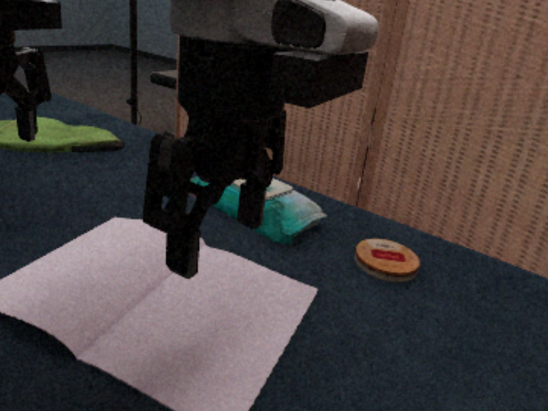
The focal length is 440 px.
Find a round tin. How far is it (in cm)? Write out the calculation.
Location: (378, 253)
Endpoints: (356, 246), (418, 267)
Span in pixels = √((418 − 356)² + (267 − 246)²) = 65 px
Real span ≈ 7.8 cm
Distance from the camera = focal length × real span / span in pixels = 440 × 7.8 / 65 = 52.8 cm
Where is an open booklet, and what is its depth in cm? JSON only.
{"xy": [133, 328], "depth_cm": 41.5}
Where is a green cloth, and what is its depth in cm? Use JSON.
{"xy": [75, 139], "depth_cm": 83.5}
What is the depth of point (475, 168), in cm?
97.7
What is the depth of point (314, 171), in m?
1.33
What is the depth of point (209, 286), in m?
0.48
